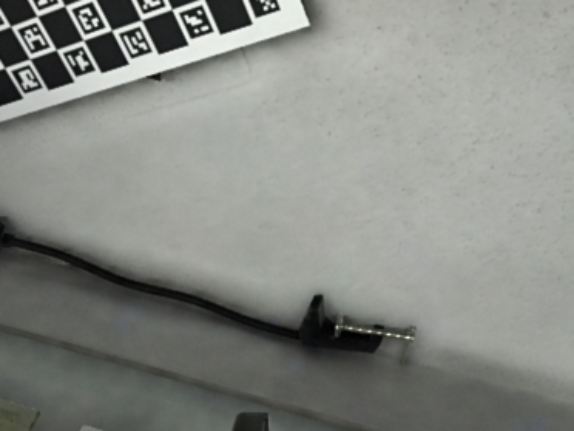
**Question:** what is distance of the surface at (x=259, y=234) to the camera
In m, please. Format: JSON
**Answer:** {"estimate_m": 0.734}

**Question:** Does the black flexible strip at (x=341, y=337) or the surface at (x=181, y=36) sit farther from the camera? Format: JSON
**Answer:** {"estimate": "black flexible strip at (x=341, y=337)"}

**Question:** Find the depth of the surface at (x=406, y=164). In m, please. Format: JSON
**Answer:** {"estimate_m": 0.640}

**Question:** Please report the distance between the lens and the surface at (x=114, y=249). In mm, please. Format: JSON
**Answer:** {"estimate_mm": 800}

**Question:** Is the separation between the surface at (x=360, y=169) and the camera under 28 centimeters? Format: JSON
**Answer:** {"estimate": false}

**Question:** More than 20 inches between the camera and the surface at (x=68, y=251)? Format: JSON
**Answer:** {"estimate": true}

